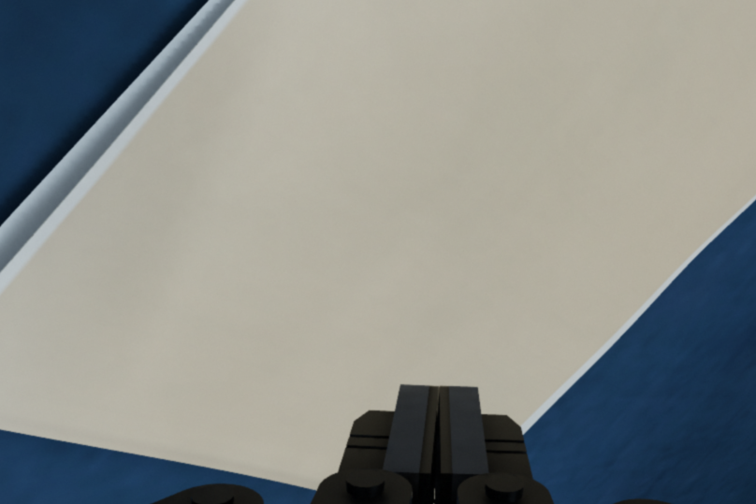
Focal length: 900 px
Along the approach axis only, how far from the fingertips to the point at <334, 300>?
96 millimetres.
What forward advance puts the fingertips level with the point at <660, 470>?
310 millimetres.
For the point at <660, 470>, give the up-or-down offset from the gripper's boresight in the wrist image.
Down by 154 millimetres.
